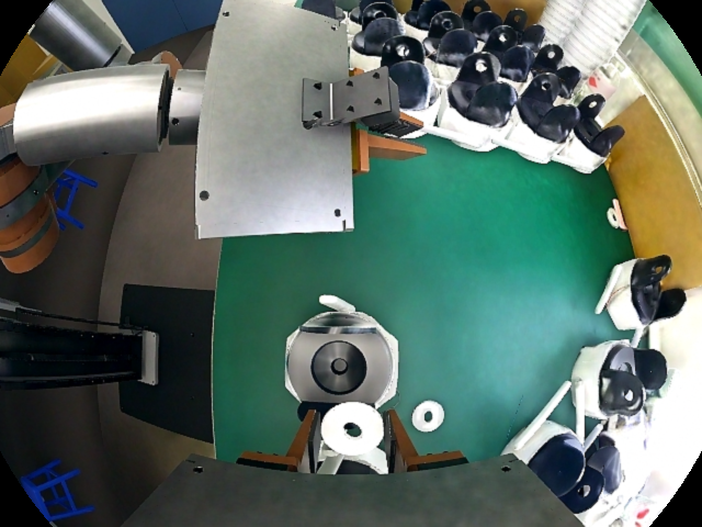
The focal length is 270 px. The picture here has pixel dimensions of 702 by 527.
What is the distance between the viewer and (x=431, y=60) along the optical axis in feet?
1.253

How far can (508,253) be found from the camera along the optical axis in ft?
1.166

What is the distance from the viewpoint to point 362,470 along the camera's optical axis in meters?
0.228

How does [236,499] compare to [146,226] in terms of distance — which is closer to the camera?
[236,499]

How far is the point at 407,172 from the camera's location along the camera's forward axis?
0.388 metres

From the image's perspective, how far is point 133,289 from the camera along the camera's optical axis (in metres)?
0.733

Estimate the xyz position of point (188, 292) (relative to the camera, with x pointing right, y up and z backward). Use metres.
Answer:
(-0.494, -0.088, -0.728)

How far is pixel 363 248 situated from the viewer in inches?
14.19

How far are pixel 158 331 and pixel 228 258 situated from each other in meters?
0.594

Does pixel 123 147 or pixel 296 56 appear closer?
pixel 123 147

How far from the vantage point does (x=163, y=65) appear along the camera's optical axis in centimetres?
8.6

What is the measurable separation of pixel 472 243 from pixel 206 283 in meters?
1.124

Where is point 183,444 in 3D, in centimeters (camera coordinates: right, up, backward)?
(-79.2, -85.5, -92.9)

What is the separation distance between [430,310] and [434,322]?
17 mm

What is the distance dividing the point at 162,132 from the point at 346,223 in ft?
0.361

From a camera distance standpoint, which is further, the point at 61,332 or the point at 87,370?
the point at 87,370

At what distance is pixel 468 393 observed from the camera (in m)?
0.310
